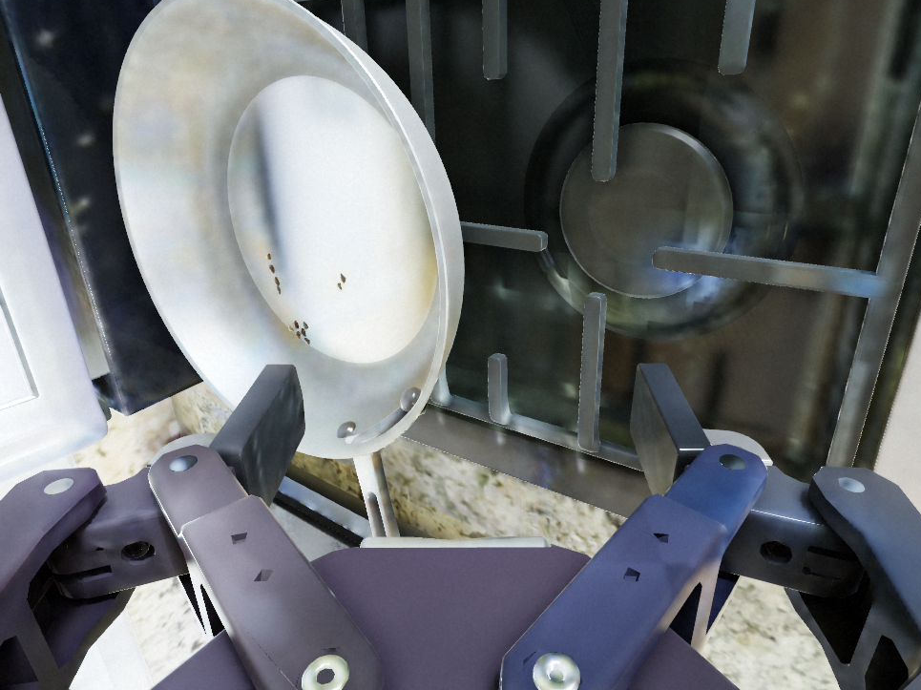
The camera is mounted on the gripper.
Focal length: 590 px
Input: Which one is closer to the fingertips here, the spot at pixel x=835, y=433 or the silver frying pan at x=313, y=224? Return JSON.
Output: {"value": "spot at pixel x=835, y=433"}
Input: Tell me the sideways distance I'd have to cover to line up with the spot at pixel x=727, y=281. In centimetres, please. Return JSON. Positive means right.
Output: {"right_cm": 12.4}
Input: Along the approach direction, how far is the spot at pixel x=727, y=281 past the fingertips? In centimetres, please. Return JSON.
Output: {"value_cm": 13.0}
